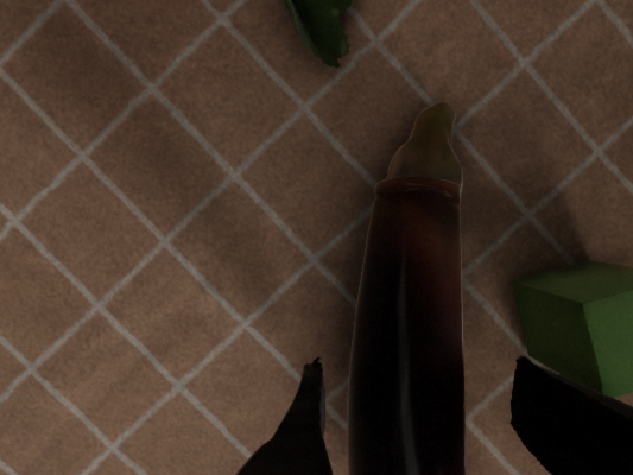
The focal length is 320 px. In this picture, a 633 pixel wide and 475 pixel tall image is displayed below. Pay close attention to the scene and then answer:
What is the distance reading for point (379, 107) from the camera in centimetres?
13.0

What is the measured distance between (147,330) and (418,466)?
0.110 meters

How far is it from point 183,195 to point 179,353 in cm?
6.5

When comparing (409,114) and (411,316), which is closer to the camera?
(411,316)

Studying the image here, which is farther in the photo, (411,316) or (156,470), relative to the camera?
(156,470)

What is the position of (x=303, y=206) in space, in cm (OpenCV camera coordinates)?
(-0.6, -1.3, 13.2)

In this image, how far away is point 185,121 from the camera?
0.127 metres

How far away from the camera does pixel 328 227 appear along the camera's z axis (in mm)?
132

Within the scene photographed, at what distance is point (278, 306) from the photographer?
134mm

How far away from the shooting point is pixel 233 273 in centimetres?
13.2

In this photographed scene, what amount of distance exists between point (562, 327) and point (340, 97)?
0.385 feet

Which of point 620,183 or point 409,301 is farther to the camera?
point 620,183

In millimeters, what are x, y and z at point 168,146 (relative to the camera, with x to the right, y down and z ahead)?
(-60, -37, 128)

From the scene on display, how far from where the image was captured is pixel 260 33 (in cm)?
12.7

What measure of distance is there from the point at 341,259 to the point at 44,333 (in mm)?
127

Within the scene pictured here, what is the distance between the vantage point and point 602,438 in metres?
0.084

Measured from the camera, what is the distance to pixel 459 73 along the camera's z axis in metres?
0.133
